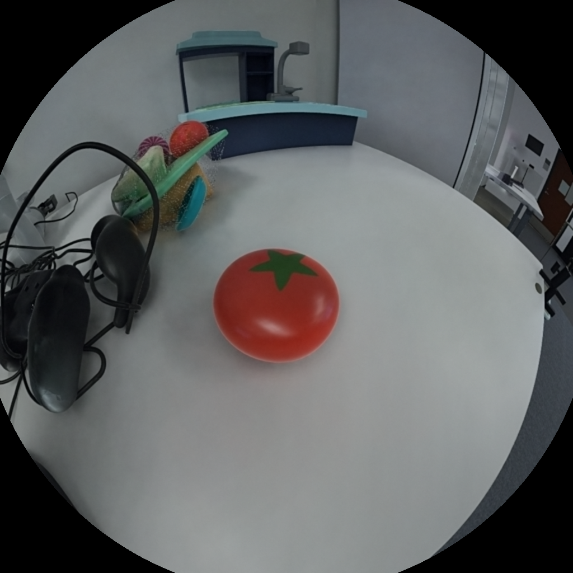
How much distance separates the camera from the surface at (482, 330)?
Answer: Its depth is about 0.119 metres.
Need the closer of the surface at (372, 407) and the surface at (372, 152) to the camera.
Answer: The surface at (372, 407).
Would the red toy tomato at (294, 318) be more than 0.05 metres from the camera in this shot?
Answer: Yes.
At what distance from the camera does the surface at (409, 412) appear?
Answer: 0.089 metres, roughly.
